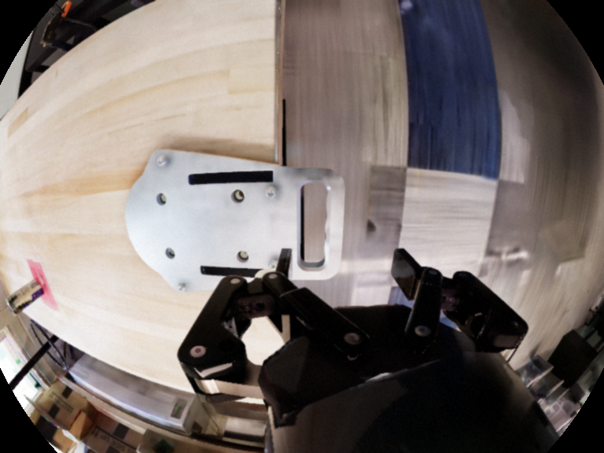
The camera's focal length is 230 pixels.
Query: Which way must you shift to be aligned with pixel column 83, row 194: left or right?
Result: Left.
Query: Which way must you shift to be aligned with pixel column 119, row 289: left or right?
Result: Left.
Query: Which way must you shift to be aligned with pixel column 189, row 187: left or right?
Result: Left.
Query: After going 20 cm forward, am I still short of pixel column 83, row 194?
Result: No.
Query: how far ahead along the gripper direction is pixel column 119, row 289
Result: About 9.9 cm.
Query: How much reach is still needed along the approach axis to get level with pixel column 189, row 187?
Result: About 7.9 cm.
